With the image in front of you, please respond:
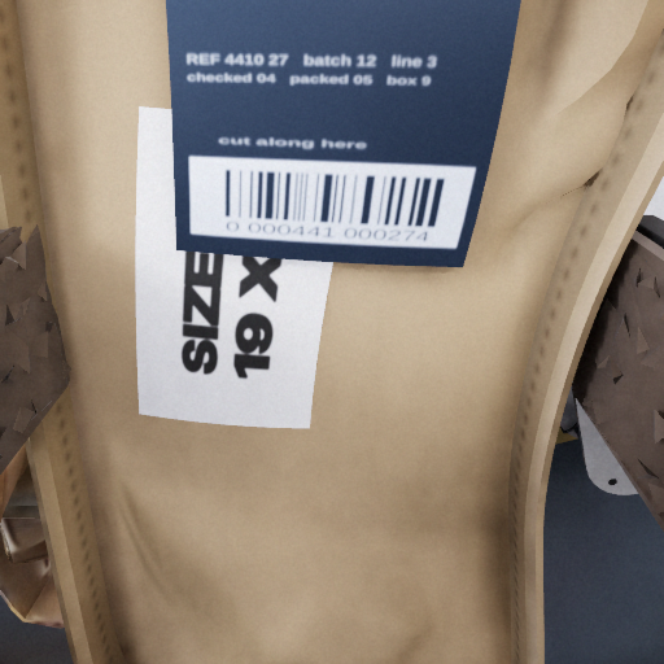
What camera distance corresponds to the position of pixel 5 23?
0.215ft

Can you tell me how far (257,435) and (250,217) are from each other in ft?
0.102

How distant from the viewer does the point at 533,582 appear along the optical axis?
93 millimetres

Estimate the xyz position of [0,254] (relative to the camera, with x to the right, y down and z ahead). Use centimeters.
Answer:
(-3.6, -0.8, 6.8)

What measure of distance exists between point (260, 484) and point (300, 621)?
2.5 centimetres

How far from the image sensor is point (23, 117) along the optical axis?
7.1 centimetres

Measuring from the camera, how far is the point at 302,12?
61 mm

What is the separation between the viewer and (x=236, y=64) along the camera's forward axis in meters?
0.063

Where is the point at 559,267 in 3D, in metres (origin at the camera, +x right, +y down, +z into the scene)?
(0.028, -0.008, 0.077)

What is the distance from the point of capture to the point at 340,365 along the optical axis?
8.0 cm

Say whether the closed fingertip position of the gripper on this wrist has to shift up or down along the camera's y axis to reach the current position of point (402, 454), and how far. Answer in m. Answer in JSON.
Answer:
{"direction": "down", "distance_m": 0.021}

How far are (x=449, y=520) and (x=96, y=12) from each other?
0.082 meters

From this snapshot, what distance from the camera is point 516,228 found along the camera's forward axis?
0.076 metres

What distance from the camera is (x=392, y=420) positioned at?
85 millimetres

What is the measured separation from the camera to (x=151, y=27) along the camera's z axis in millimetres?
65

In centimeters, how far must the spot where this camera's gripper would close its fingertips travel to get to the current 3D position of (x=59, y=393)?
3.8

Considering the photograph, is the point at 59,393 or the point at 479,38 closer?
the point at 479,38

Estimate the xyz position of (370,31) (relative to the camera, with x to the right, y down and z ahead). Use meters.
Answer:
(0.004, -0.030, 0.061)

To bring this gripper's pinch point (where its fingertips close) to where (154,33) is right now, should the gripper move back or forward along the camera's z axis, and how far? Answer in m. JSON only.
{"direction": "back", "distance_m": 0.017}

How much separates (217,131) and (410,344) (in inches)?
1.37

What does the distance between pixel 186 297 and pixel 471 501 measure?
0.174 ft

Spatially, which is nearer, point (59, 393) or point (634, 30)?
point (634, 30)

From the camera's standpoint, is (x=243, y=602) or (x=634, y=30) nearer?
(x=634, y=30)

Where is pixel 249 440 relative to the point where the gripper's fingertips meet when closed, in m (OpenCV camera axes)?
(-0.010, 0.018, 0.003)
